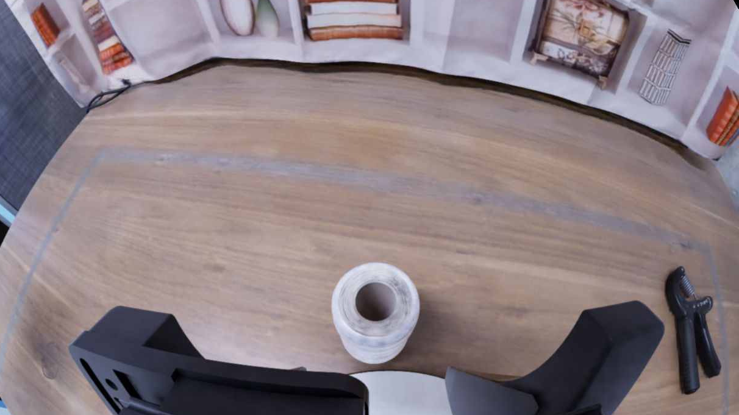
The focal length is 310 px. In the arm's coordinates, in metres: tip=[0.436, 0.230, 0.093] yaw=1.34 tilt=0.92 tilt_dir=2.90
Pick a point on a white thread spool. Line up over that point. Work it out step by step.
White thread spool: at (372, 336)
Going straight down, the gripper lands at: (374, 380)
Error right in the image ≈ -0.003 m
Error up in the image ≈ 0.021 m
Image right, in the arm's axes = (cos(yaw), sin(yaw)) = (cos(1.34), sin(1.34)) = (0.229, 0.973)
Image up, in the arm's axes = (-sin(yaw), cos(yaw)) = (-0.973, 0.229)
Move = error right × image right + error up × image up = -0.003 × (0.229, 0.973) + 0.021 × (-0.973, 0.229) = (-0.021, 0.002) m
Goal = tip + move = (0.436, 0.230) + (-0.021, 0.002) = (0.415, 0.232) m
Length of the move = √((-0.021)² + 0.002²) = 0.021 m
Lined up before moving (within 0.02 m)? 0.021 ≥ 0.02, so no
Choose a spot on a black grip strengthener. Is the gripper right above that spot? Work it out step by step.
Black grip strengthener: at (685, 315)
Going straight down, the gripper lands at: (374, 380)
Error right in the image ≈ 0.368 m
Error up in the image ≈ 0.013 m
Image right, in the arm's axes = (cos(yaw), sin(yaw)) = (cos(1.34), sin(1.34)) = (0.229, 0.973)
Image up, in the arm's axes = (-sin(yaw), cos(yaw)) = (-0.973, 0.229)
Move = error right × image right + error up × image up = 0.368 × (0.229, 0.973) + 0.013 × (-0.973, 0.229) = (0.072, 0.361) m
Goal = tip + move = (0.436, 0.230) + (0.072, 0.361) = (0.508, 0.591) m
Length of the move = √(0.072² + 0.361²) = 0.368 m
Lined up (within 0.02 m)? 0.368 ≥ 0.02, so no
